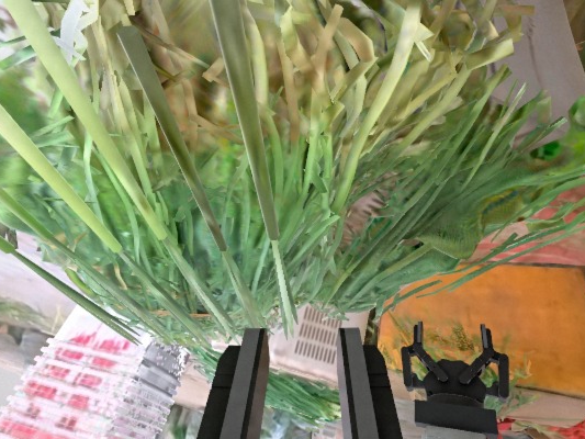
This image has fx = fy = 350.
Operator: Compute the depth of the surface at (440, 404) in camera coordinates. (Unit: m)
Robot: Estimated at 0.411 meters.
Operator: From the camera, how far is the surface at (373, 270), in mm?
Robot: I'd estimate 407 millimeters.
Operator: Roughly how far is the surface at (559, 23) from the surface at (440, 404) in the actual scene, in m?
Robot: About 0.434 meters apart.
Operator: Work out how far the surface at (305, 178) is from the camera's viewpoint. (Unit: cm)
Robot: The depth is 17.6 centimeters.
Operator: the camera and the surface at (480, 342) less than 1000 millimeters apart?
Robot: Yes.
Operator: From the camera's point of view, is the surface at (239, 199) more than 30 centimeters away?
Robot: No.
